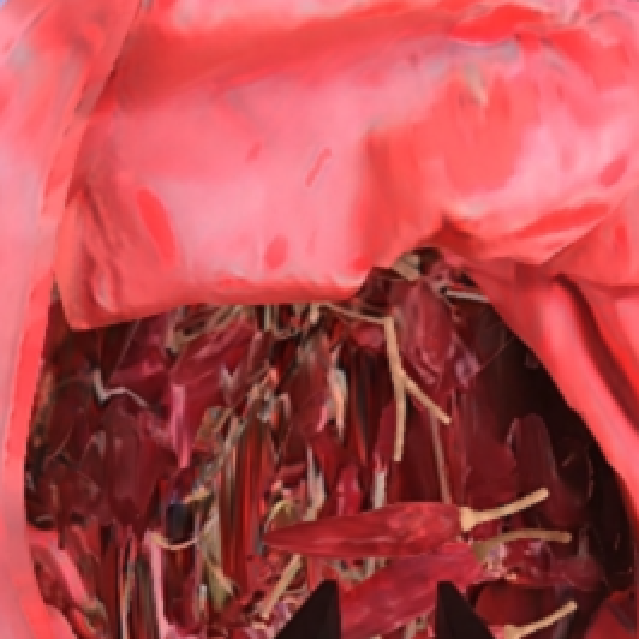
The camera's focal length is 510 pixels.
In this picture, how far from the camera is the red chili at (x=330, y=539) (centimeters)?
19.2 centimeters.
Between the spot at pixel (x=8, y=399) and the spot at pixel (x=106, y=580), which is further from where the shot was taken?
The spot at pixel (x=106, y=580).
Is the spot at pixel (x=450, y=563) nearer to the camera than the spot at pixel (x=183, y=253), or the other way round?
The spot at pixel (x=183, y=253).
So which is further, the forked tan stalk at (x=414, y=390) or the spot at pixel (x=246, y=166)?
The forked tan stalk at (x=414, y=390).
distance the spot at pixel (x=450, y=563) and the forked tan stalk at (x=414, y=390)
I need it in centimeters.
7.5 centimeters.
Tell me the distance between the spot at pixel (x=183, y=253) and the red chili at (x=330, y=539). I need it in centimeters.
12.3 centimeters.
Range to the spot at pixel (x=104, y=380) (centimeters)?
16.5 centimeters.
